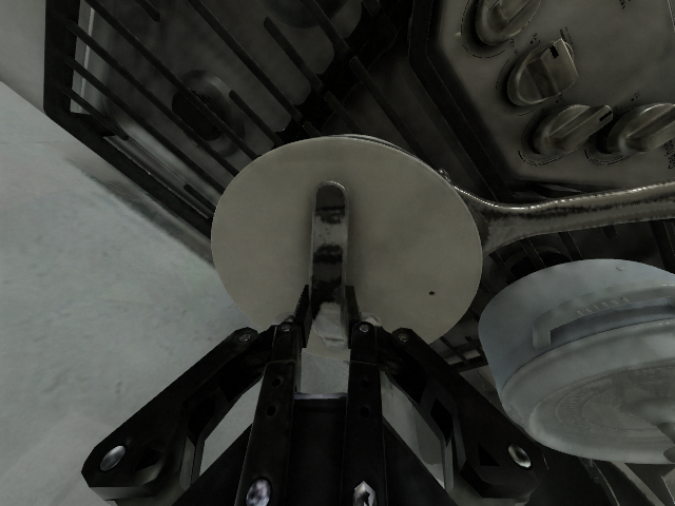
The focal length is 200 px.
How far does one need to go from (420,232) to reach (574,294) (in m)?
0.221

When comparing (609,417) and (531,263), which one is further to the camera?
(531,263)

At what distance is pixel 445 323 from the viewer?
15.8cm

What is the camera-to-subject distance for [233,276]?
166mm

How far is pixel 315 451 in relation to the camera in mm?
61

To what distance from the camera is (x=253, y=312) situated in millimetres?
187

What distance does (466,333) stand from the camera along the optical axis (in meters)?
0.418

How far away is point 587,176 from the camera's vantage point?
0.230m

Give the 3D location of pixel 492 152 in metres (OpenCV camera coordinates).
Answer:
(0.181, -0.118, 0.232)

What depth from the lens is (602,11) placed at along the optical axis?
17.1 cm

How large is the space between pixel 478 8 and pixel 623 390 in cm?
37.2

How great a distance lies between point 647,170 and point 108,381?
2.034ft

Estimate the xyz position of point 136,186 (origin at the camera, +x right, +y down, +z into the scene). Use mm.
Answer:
(-335, -112, 331)

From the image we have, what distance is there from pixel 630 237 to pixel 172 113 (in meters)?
0.632

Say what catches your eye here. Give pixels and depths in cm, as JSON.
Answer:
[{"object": "hob grate", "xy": [65, 22], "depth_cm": 19.7}, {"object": "stove knob", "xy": [574, 132], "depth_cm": 18.1}, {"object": "pot", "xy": [576, 288], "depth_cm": 21.1}]

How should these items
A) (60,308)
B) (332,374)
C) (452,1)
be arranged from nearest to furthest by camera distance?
1. (452,1)
2. (60,308)
3. (332,374)

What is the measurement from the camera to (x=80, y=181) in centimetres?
27.8

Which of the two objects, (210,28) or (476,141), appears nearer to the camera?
(476,141)
